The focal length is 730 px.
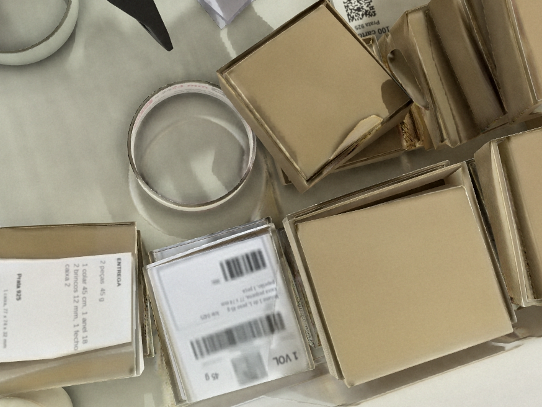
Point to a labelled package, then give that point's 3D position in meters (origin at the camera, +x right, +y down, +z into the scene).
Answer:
[213,320], at (-0.031, 0.063, 0.393)

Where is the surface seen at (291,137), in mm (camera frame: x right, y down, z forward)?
(11, -37, 410)

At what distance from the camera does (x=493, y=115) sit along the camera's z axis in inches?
14.17

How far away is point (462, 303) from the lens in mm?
312

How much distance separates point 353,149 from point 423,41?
0.232 feet

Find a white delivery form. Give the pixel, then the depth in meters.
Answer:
(82,314), 0.381 meters

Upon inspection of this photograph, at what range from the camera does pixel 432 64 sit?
15.23 inches

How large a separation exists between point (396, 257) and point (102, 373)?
0.172 m

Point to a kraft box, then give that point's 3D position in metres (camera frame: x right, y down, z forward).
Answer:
[312, 95], at (0.024, -0.061, 0.414)

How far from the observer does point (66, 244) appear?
387mm

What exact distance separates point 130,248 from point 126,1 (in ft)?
0.428

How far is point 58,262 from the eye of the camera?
0.383 m

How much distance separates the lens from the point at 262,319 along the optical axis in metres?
0.398

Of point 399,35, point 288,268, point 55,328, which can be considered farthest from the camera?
point 288,268

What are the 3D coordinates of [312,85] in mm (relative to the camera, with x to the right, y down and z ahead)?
(24, -67, 415)

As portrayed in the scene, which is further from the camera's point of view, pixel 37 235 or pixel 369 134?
pixel 369 134

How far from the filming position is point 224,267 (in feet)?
1.294

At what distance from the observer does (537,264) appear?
313mm

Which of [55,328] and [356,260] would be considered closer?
[356,260]

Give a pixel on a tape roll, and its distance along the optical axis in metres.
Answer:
(59, 36), 0.455 metres

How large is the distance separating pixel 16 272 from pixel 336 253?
0.572ft
